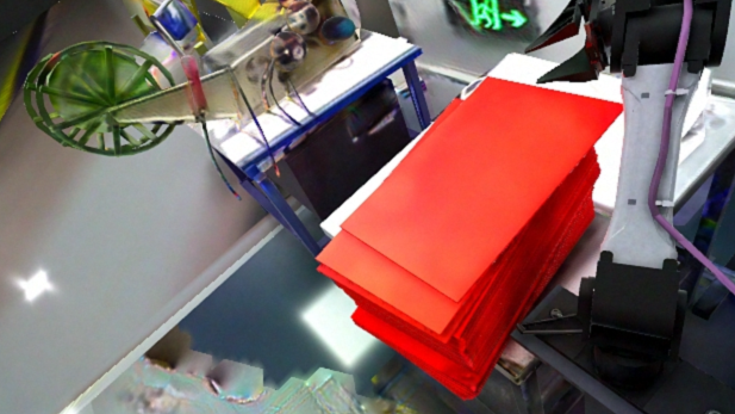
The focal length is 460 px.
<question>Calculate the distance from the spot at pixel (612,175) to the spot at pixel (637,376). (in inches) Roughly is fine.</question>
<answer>16</answer>
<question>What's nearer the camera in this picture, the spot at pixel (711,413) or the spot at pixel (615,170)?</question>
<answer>spot at pixel (711,413)</answer>
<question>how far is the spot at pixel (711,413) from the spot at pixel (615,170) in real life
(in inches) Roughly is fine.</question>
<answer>17</answer>
